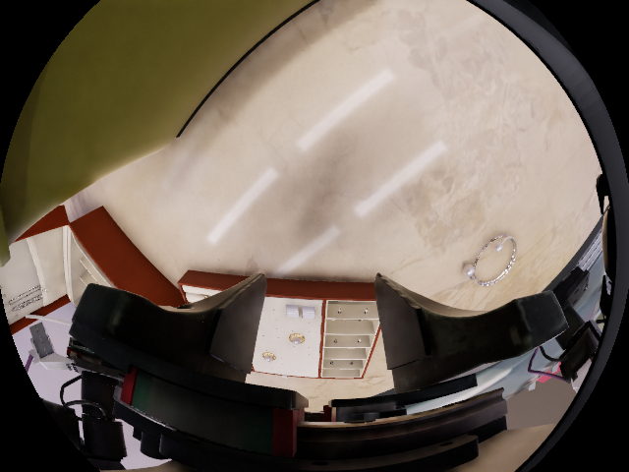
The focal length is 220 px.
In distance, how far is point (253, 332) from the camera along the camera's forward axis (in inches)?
4.58

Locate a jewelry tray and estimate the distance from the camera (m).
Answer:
(352, 292), 0.190 m

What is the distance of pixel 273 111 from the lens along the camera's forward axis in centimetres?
14.4

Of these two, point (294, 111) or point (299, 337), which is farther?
point (299, 337)

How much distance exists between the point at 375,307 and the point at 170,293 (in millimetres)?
232

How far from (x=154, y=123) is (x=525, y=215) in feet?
1.114

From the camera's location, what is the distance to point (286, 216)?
0.593ft

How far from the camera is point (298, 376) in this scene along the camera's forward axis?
0.820 feet

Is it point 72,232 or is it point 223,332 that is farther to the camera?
point 72,232

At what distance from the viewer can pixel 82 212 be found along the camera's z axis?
193mm

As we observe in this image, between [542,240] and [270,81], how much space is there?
34.5 centimetres

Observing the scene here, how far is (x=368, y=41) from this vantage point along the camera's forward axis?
0.115 meters

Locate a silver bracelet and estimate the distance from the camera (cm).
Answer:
(471, 269), 17.8 cm

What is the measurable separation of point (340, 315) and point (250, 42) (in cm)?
23.8

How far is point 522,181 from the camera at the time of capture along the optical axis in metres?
0.147

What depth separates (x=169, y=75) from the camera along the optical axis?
7.2 centimetres

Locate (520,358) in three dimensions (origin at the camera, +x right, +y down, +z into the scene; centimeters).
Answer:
(48.3, 28.7, 29.3)

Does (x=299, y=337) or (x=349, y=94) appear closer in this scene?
(x=349, y=94)

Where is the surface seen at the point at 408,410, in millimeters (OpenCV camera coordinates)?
(223, 415, 372)
